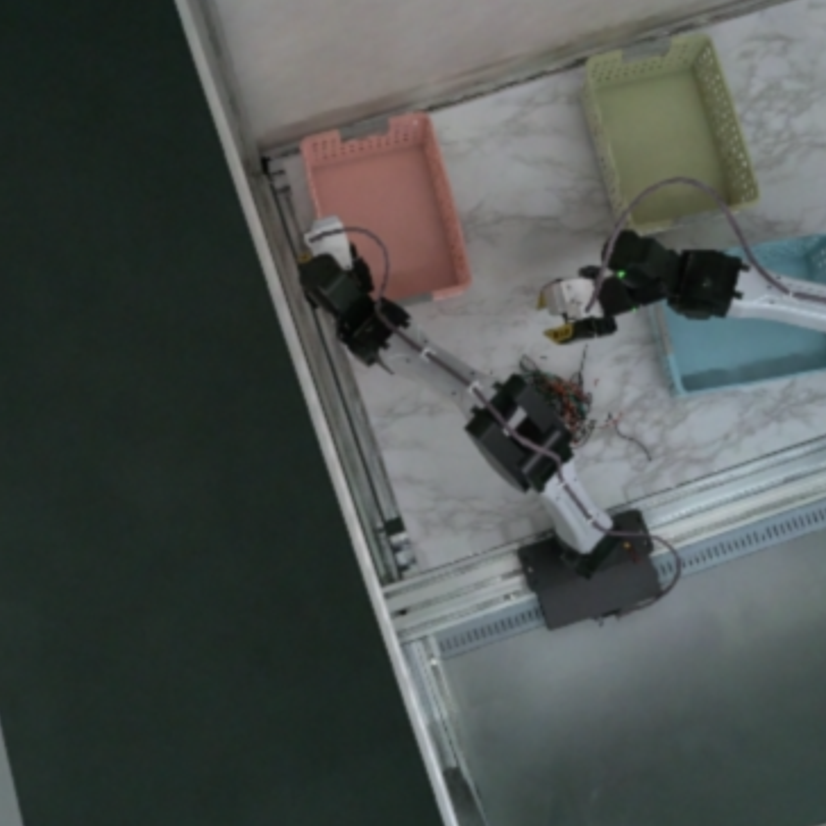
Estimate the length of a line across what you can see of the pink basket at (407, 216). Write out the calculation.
Actual size ≈ 30.3 cm
Opposite edges: (363, 122), (408, 306)
Size in the image = √((408 − 363)² + (306 − 122)²) = 189 px
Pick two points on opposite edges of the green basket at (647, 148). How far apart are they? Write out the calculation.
Actual size ≈ 22.2 cm
Opposite edges: (597, 154), (737, 114)
Size in the image = √((737 − 597)² + (154 − 114)²) = 146 px
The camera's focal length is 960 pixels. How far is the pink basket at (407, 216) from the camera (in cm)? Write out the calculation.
Depth = focal length × actual size ÷ size in the image = 960 × 30.3 ÷ 189 = 153.9 cm
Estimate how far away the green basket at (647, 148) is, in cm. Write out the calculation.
Depth = focal length × actual size ÷ size in the image = 960 × 22.2 ÷ 146 = 146.0 cm
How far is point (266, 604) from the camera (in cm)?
222.5
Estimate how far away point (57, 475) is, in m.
2.27
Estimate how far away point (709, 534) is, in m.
1.48
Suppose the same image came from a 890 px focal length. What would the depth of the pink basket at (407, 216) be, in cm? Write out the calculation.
Depth = focal length × actual size ÷ size in the image = 890 × 30.3 ÷ 189 = 142.7 cm
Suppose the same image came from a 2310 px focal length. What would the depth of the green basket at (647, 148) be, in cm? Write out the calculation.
Depth = focal length × actual size ÷ size in the image = 2310 × 22.2 ÷ 146 = 351.2 cm
